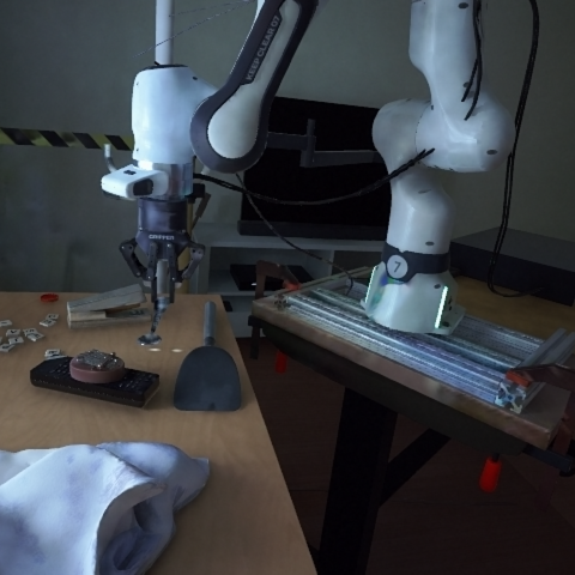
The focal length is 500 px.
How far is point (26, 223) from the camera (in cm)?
238.5
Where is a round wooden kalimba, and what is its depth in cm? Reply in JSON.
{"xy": [80, 367], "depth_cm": 63.2}
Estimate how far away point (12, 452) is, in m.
0.537
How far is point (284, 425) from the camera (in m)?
1.893
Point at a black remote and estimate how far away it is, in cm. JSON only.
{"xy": [56, 373], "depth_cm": 64.4}
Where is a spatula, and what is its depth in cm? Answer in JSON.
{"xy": [203, 385], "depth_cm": 67.7}
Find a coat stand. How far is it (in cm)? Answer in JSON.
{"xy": [162, 40], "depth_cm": 108.7}
